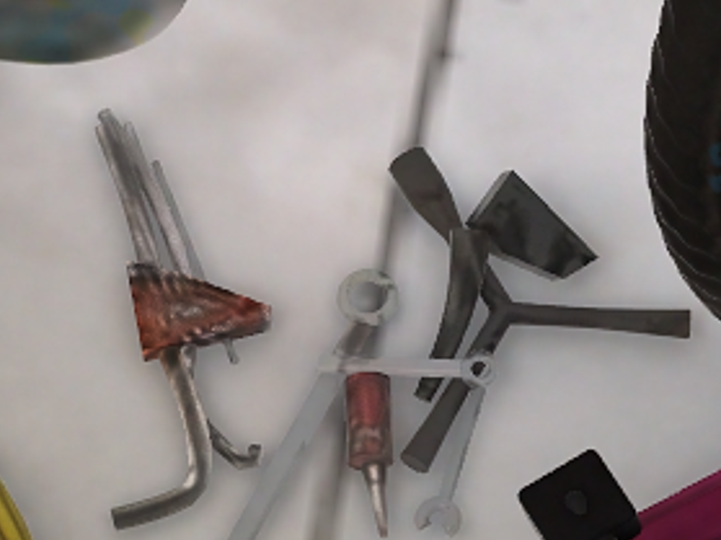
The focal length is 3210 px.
Depth estimate for the black angular block at (x=531, y=236), please. (Unit: m)
=> about 1.65 meters
What distance is the small silver wrench at (x=422, y=515) from the camera at? (Unit: m)
=> about 1.61 meters
Depth-wise, how much farther is the point at (x=226, y=326) than the point at (x=608, y=533)? (Unit: m)
=> about 0.22 meters
When you look at this photo, can you tell me which of the two, the point at (x=249, y=298) or the point at (x=554, y=533), is positioned farther away from the camera that took it?
=> the point at (x=249, y=298)
I need to know if the point at (x=657, y=143) is closer than 0.78 meters to the camera. Answer yes or no.
=> no
Need depth of the point at (x=518, y=218) from the camera. (Unit: m)
=> about 1.65 meters
What is the depth value of the point at (x=360, y=461)? (Unit: m)
=> about 1.62 meters
Straight-line distance, the small silver wrench at (x=422, y=515) to the point at (x=249, y=298)? (Unit: m)
=> about 0.15 meters
